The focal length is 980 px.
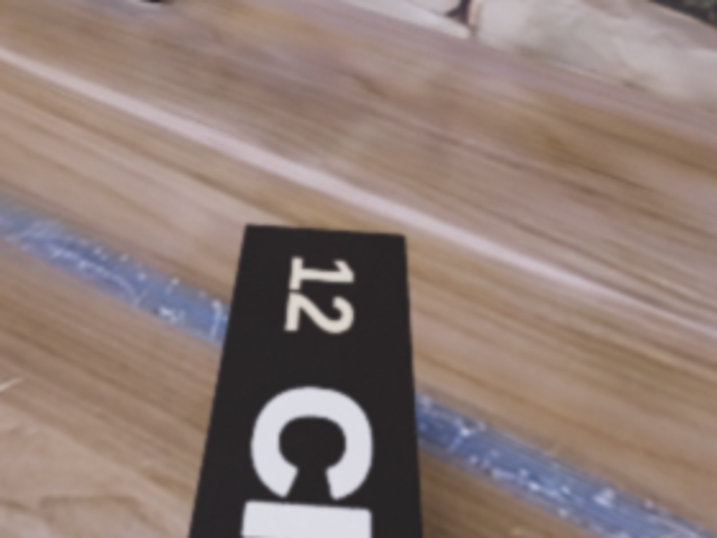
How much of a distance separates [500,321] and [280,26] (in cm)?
26.0

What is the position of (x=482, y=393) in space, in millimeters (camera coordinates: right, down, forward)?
(41, 41, 333)

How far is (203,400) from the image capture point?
0.319 metres

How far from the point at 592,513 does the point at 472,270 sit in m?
0.116

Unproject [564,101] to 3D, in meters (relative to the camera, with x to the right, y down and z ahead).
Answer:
(0.104, -0.085, 0.500)

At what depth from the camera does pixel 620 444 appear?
1.049 feet

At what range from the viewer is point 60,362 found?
1.075 feet

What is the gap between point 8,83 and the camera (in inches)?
18.69

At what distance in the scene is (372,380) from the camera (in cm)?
21.6

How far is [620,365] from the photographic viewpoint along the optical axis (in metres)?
0.349

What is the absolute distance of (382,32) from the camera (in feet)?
1.808

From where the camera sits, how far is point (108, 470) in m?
0.294

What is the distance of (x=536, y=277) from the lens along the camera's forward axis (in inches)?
15.12

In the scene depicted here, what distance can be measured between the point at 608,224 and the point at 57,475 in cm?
24.4

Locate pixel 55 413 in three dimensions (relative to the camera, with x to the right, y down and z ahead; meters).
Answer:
(-0.096, 0.046, 0.310)

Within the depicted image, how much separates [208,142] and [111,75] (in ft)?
0.269

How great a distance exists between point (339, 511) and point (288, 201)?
0.783 ft
